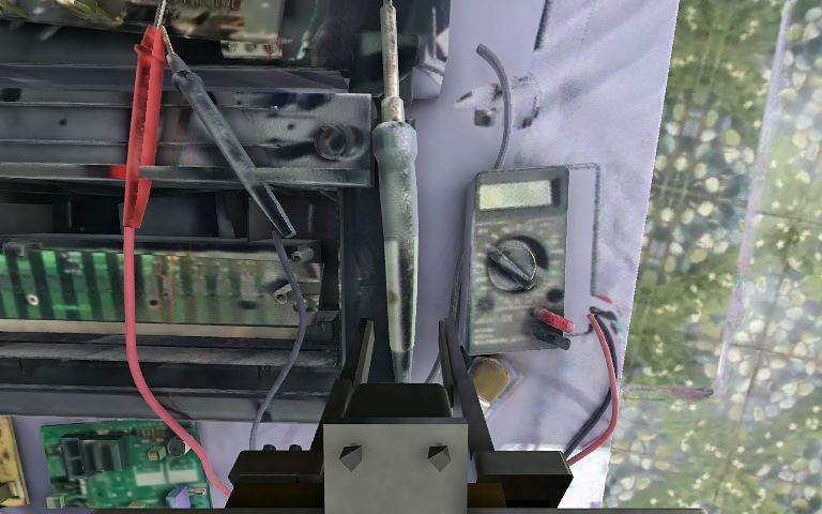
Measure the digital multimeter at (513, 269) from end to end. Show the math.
Real size ≈ 13.2 cm
Edge pixels: (510, 168), (517, 352)
Apparent size = √((517 - 510)² + (352 - 168)²) = 184 px
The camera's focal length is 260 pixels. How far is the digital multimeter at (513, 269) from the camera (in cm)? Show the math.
Depth = focal length · real size / apparent size = 260 · 13.2 / 184 = 18.7 cm
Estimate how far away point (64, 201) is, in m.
0.21
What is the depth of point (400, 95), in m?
0.18
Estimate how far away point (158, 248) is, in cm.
16.2
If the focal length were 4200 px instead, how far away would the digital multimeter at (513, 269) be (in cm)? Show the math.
Depth = focal length · real size / apparent size = 4200 · 13.2 / 184 = 301.3 cm
